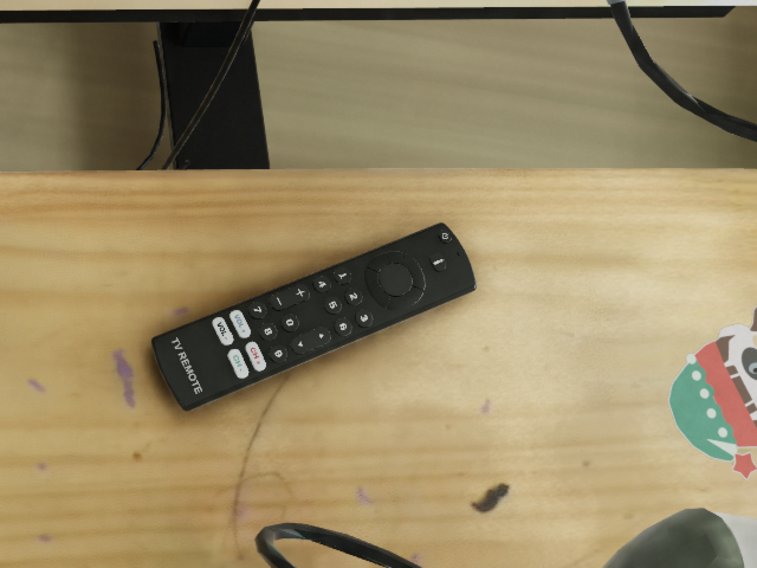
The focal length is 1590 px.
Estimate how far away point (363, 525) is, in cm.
72.7
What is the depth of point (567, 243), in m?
0.795
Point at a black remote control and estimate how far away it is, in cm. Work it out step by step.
Position in the image: (435, 263)
Endpoints: (162, 377), (467, 255)
Size in the image = √((467 - 162)² + (377 - 255)²) = 328 px
Real size ≈ 15.7 cm
Depth = focal length · real size / size in the image = 1590 · 15.7 / 328 = 76.1 cm
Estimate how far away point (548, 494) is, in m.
0.756
